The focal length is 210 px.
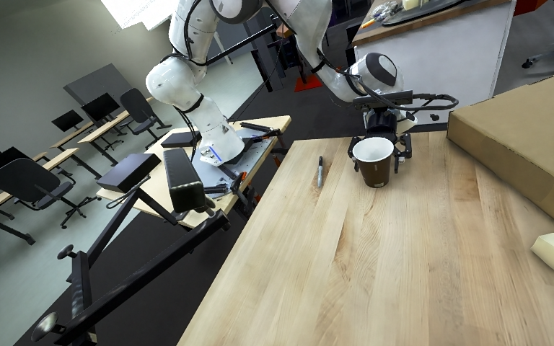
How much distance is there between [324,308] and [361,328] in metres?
0.067

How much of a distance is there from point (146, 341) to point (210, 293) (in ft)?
4.787

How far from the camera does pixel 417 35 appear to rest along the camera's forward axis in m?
1.342

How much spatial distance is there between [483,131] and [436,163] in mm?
114

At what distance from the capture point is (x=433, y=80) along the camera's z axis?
1473 mm

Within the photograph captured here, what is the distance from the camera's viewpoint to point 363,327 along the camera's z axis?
1.172 feet

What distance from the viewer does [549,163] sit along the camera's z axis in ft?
1.128

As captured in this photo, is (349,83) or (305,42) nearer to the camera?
(305,42)

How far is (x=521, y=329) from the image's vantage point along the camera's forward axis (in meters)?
0.290

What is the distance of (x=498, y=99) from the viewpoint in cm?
48.2

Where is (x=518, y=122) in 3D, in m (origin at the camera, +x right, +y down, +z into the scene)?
(0.481, -0.101, 0.420)

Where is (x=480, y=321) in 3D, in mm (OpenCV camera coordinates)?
(299, 219, 310)

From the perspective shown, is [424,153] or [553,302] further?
[424,153]

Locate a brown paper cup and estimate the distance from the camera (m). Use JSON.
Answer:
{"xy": [378, 169], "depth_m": 0.492}

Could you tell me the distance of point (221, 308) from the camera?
0.480 meters

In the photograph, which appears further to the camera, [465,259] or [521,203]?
[521,203]

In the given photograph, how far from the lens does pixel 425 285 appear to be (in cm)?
36.4

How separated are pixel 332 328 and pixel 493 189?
0.427 m
